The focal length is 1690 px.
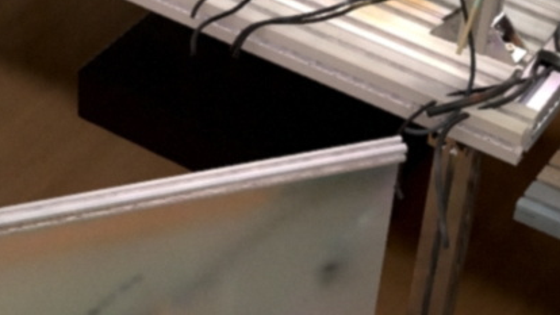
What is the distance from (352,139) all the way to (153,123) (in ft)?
0.991

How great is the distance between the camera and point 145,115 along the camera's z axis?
100.39 inches

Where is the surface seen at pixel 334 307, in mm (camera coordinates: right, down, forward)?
(54, 148, 1674)

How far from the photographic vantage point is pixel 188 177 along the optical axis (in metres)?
1.498

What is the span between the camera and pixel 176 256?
154.7 cm

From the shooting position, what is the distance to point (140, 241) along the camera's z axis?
1518 millimetres

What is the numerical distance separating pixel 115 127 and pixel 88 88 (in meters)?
0.073

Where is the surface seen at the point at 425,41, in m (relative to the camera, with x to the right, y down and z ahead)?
(0.140, -0.112, 1.624)

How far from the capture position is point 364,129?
2524 mm

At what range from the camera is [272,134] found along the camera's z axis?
2499 millimetres

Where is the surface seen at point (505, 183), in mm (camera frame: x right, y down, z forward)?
(347, 40, 2599)

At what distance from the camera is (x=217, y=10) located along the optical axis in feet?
5.397

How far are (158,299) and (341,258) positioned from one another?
183 millimetres

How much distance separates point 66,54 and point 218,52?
27.8cm

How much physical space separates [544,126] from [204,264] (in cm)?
34.4

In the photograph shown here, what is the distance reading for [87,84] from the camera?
2584mm

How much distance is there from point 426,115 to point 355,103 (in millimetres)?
993

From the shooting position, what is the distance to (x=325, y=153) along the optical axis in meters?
1.536
